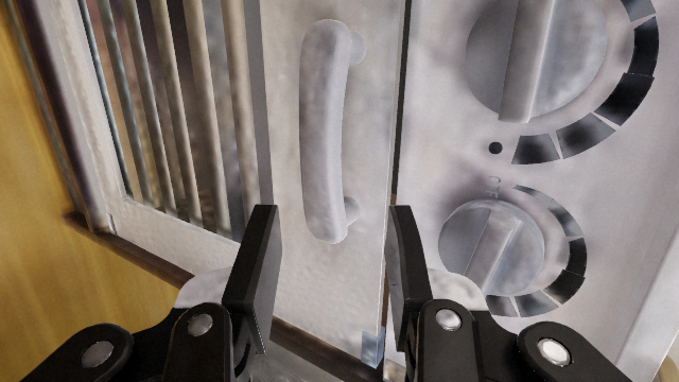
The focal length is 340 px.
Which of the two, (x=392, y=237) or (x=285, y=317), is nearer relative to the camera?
(x=392, y=237)

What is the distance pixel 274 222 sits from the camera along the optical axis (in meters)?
0.098

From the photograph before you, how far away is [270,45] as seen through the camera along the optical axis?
0.171 m

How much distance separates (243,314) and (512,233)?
0.098m

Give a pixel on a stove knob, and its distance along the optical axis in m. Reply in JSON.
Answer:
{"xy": [537, 67], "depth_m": 0.093}

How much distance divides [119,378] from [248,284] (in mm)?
28

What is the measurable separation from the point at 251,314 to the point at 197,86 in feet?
0.613

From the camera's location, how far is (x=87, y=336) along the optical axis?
2.50 inches

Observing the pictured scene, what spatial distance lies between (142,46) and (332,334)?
0.237m

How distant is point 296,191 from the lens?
19.5 cm

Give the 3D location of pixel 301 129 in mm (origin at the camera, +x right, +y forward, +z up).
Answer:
(-16, 139, 25)

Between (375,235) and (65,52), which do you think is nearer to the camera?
(375,235)

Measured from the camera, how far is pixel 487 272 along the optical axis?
0.397ft

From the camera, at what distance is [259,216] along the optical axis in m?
0.098

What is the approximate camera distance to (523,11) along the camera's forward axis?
0.090 metres

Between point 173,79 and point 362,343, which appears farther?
point 173,79

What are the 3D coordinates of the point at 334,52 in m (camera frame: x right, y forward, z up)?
(-0.002, 0.125, 0.052)

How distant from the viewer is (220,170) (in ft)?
0.769
